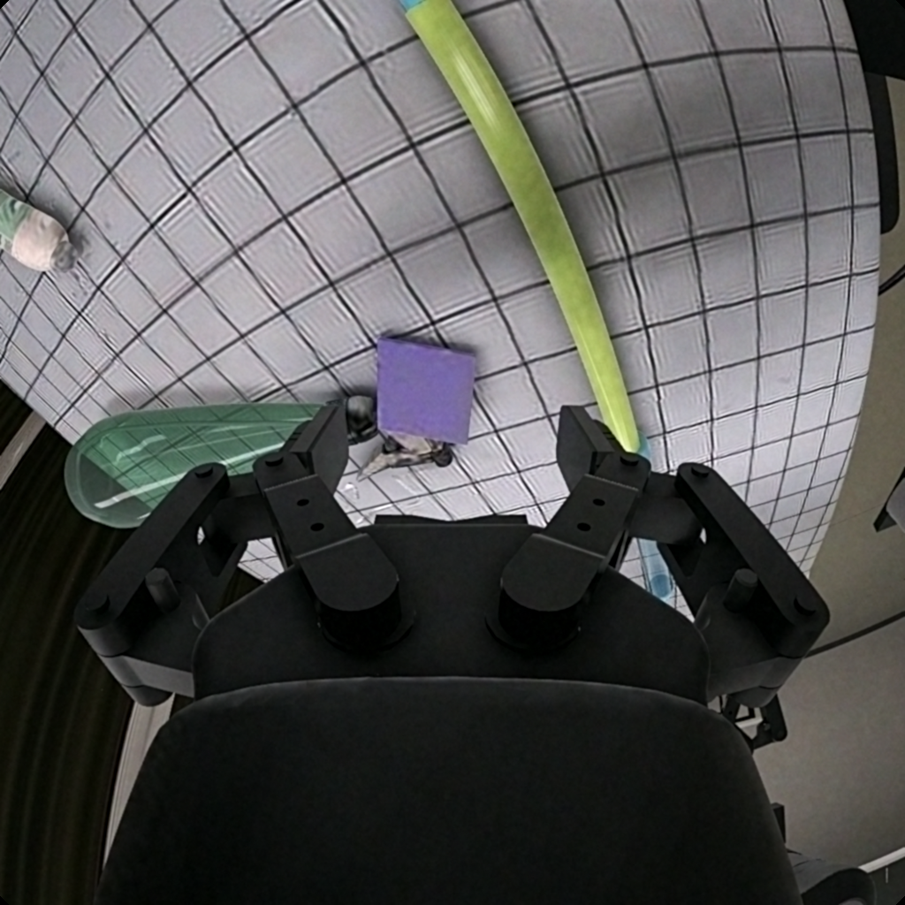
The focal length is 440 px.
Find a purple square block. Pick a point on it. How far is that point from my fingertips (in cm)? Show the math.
Where the fingertips would meet: at (452, 428), depth ≈ 15.1 cm
Purple square block: at (437, 375), depth ≈ 25.1 cm
Forward = object depth - fingertip depth = 25.1 - 15.1 = 10.0 cm
Right of the fingertips ≈ -0.9 cm
Down from the fingertips ≈ -3.6 cm
Total distance = √(forward² + right² + down²) = √(10.0² + (-0.9)² + (-3.6)²) = 10.7 cm
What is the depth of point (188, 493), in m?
0.090
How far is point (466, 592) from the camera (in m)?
0.068
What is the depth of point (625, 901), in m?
0.012
